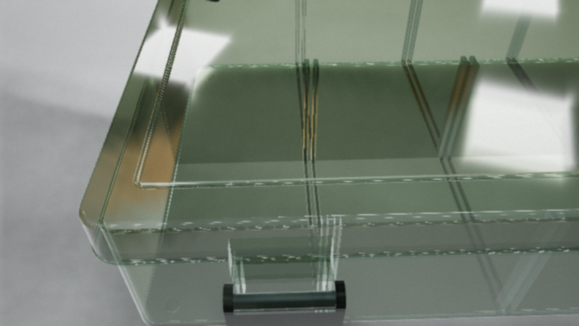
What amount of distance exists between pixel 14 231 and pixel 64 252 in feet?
0.066

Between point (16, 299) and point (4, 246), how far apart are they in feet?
0.071

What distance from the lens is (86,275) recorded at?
139 mm

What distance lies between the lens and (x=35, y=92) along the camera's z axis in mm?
206

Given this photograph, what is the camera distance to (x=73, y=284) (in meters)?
0.137

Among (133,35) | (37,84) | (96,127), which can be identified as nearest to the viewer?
(96,127)

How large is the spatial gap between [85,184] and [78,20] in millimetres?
126

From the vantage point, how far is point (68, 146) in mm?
180

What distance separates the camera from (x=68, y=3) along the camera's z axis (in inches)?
10.53

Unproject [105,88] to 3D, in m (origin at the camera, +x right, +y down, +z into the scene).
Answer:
(-0.080, -0.032, 0.208)

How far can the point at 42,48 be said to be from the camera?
23.2 cm

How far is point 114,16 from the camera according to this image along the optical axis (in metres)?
0.256

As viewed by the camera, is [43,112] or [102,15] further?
[102,15]

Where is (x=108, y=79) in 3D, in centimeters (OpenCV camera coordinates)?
(-8.0, -3.7, 21.3)

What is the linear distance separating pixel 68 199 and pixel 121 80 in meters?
0.071

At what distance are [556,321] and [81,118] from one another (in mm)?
179

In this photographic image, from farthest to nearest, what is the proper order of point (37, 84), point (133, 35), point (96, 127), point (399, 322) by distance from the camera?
point (133, 35) > point (37, 84) > point (96, 127) > point (399, 322)

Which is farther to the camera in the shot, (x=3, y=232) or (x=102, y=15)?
(x=102, y=15)

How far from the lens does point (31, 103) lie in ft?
0.655

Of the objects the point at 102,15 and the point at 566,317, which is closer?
the point at 566,317

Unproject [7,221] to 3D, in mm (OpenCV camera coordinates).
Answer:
(-90, 19, 154)

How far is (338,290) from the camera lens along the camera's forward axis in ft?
0.328
